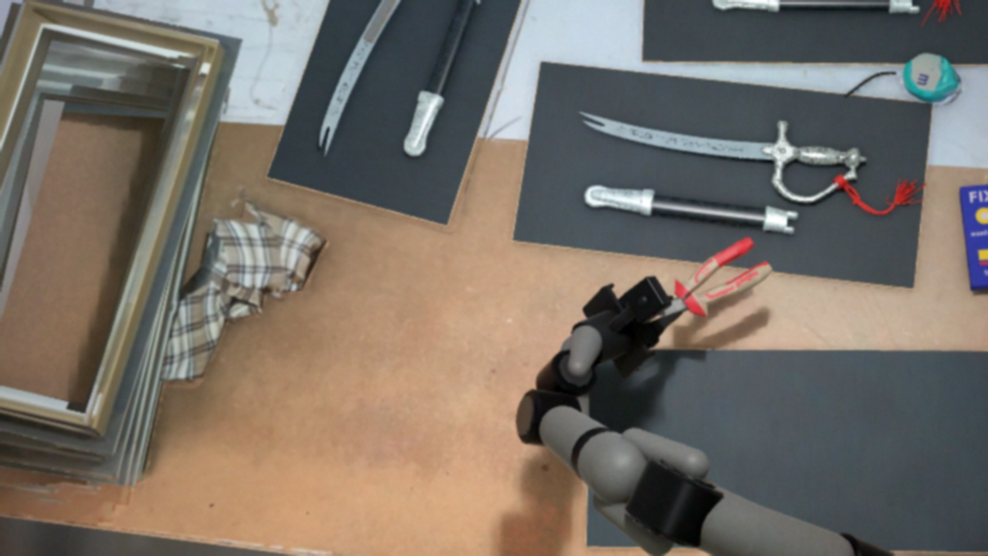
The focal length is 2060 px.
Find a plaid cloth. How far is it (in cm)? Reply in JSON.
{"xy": [250, 261], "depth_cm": 269.6}
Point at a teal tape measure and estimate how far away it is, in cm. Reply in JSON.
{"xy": [924, 77], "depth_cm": 268.6}
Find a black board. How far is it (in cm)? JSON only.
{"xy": [580, 167], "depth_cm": 271.7}
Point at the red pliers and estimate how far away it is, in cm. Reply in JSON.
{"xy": [700, 273], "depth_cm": 253.2}
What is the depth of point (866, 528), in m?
2.543
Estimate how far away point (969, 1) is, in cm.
273.4
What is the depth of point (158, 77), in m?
2.664
